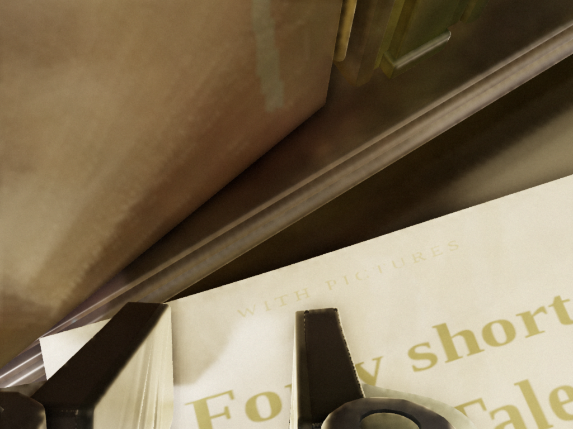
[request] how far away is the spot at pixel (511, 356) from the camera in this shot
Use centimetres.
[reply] Approx. 10.6cm
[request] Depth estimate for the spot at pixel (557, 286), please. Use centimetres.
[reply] Approx. 11.1cm
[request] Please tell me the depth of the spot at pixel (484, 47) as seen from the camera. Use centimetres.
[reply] Approx. 14.4cm
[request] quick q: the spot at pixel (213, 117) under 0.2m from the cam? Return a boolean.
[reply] True
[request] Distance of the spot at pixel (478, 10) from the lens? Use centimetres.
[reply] Approx. 14.2cm
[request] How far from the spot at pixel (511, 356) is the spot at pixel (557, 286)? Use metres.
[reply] Approx. 0.019m
